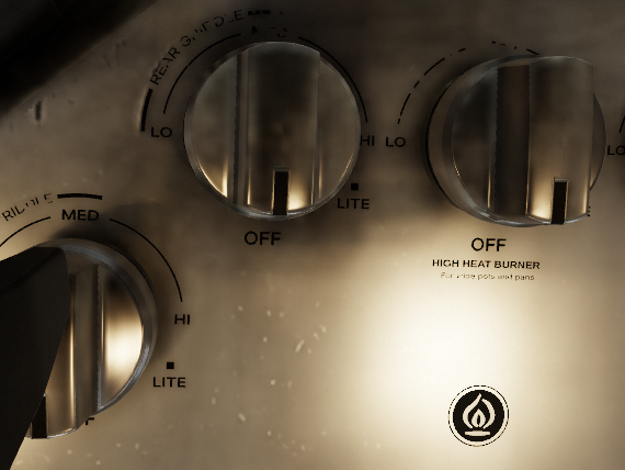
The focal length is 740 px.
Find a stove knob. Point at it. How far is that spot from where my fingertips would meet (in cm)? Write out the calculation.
Where the fingertips would meet: at (360, 288), depth ≈ 11.0 cm
Stove knob: at (535, 132), depth ≈ 16.3 cm
Ahead = object depth − fingertip depth = 16.3 − 11.0 = 5.3 cm
Right of the fingertips ≈ 4.3 cm
Down from the fingertips ≈ -2.8 cm
Distance = √(ahead² + right² + down²) = √(5.3² + 4.3² + (-2.8)²) = 7.4 cm
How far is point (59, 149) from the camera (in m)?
0.192
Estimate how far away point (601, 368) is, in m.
0.210
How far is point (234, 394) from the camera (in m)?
0.201
